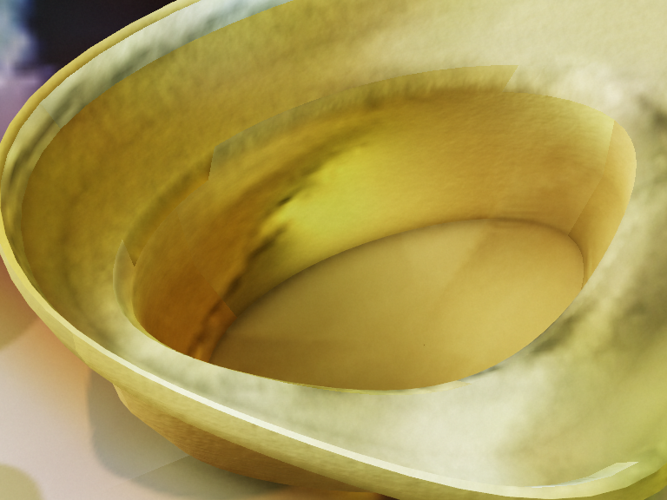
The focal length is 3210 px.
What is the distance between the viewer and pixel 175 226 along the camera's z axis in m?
1.299

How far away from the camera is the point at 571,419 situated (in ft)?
4.040

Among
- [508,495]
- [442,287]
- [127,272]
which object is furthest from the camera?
[442,287]

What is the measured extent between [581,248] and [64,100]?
0.232 metres

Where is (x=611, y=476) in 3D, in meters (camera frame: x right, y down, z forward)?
(0.104, 0.085, 1.193)

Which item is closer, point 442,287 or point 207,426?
point 207,426

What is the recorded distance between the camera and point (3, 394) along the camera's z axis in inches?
54.57

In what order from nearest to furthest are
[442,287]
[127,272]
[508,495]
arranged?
[508,495]
[127,272]
[442,287]

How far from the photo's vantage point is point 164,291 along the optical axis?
1318 mm

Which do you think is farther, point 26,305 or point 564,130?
point 26,305

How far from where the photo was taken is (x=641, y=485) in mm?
1195

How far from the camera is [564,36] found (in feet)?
4.296

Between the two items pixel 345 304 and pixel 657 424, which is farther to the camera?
pixel 345 304

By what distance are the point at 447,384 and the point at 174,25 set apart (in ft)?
0.622

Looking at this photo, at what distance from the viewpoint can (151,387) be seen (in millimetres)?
1224

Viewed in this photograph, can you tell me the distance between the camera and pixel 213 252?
1.336 metres

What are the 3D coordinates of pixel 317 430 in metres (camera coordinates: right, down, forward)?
(-0.006, 0.069, 1.230)

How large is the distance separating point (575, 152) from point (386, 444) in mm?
177

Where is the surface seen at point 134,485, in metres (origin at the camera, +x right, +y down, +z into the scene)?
(-0.084, 0.099, 1.345)

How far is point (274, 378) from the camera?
1.351 metres

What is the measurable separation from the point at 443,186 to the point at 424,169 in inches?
0.55

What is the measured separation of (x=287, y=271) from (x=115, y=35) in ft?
0.448

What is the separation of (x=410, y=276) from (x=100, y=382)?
0.142m
